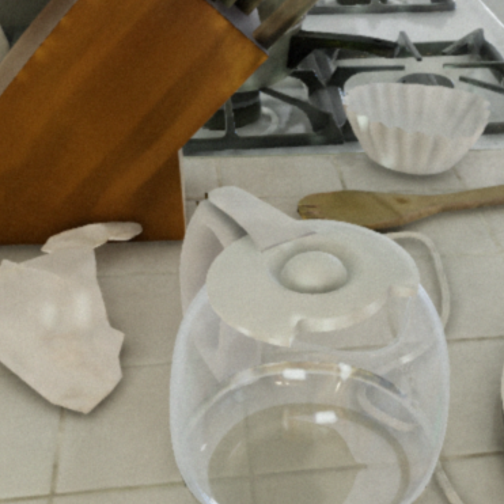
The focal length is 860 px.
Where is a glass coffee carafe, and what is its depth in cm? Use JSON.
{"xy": [304, 379], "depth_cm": 38.1}
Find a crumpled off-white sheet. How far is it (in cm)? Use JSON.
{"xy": [71, 359], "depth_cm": 55.0}
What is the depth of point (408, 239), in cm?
71.8
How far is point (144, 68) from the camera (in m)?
0.602
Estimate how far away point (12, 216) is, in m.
0.656
